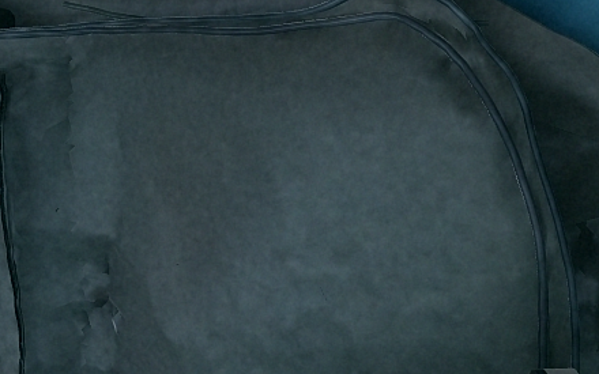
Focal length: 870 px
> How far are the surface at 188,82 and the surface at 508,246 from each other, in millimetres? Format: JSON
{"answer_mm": 93}
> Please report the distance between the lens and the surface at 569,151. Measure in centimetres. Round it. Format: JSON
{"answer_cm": 20}
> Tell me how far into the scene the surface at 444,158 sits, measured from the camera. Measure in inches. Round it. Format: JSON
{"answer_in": 7}
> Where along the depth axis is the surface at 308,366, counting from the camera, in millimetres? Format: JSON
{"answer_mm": 214}
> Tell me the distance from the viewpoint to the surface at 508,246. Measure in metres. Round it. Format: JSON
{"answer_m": 0.18}
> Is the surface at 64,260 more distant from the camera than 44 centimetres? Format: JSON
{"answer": false}
